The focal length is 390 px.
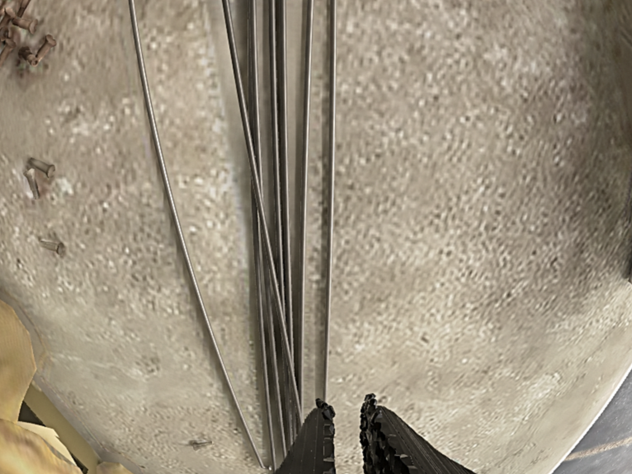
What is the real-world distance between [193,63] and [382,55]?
58mm

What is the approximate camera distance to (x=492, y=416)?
19.6 cm

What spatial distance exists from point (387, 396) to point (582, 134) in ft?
0.48

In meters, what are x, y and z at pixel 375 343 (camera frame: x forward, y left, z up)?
(0.162, -0.025, -0.045)

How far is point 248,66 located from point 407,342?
0.414ft

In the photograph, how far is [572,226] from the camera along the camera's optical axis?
5.59 inches

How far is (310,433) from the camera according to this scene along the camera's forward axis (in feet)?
0.23

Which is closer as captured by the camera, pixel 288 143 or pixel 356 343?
pixel 288 143

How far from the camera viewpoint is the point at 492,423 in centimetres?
19.9

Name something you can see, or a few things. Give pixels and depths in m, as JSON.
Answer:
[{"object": "straight spoke", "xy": [304, 192], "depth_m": 0.127}]

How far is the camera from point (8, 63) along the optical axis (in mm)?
100

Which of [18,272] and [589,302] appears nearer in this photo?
[18,272]

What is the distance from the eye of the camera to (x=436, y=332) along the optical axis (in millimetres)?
161

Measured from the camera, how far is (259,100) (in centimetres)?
11.5

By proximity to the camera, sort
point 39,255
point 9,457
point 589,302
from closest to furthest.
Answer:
point 9,457
point 39,255
point 589,302

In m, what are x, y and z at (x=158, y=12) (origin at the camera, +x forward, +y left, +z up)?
(0.099, 0.048, 0.068)

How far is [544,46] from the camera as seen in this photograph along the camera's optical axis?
0.11 meters

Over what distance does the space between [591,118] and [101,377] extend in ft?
0.81
